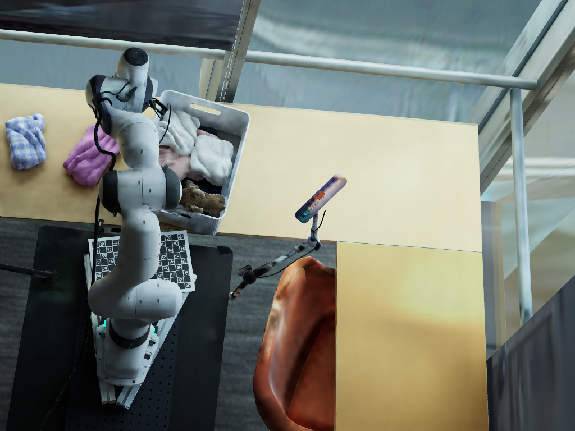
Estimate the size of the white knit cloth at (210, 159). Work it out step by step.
Real size ≈ 13.4 cm
Endpoints: (191, 155), (231, 165)
Size in the image = √((231 − 191)² + (165 − 155)²) = 41 px
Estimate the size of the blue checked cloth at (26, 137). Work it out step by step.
Real size ≈ 16.7 cm
Endpoints: (23, 117), (31, 167)
Size in the image = √((31 − 23)² + (167 − 117)²) = 51 px
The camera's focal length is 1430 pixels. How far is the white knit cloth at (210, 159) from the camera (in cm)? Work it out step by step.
Distance = focal length × real size / size in the image = 1430 × 13.4 / 41 = 467.4 cm
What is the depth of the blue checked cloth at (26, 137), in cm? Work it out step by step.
Distance = focal length × real size / size in the image = 1430 × 16.7 / 51 = 468.3 cm
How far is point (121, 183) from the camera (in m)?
3.710
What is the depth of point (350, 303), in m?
4.450
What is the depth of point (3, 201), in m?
4.393
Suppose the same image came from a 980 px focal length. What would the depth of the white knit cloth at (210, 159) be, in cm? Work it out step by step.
Distance = focal length × real size / size in the image = 980 × 13.4 / 41 = 320.3 cm
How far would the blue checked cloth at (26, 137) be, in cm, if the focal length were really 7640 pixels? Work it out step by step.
Distance = focal length × real size / size in the image = 7640 × 16.7 / 51 = 2501.7 cm
